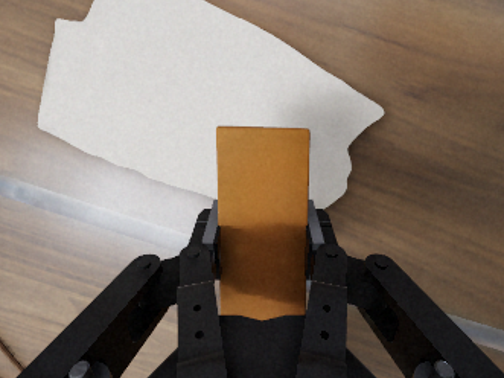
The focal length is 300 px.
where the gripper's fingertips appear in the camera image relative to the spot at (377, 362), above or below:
above
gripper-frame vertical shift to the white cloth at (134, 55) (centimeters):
6.7 up
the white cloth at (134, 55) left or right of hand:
left
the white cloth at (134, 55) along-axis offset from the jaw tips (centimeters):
12.4
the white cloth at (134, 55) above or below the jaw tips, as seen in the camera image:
above
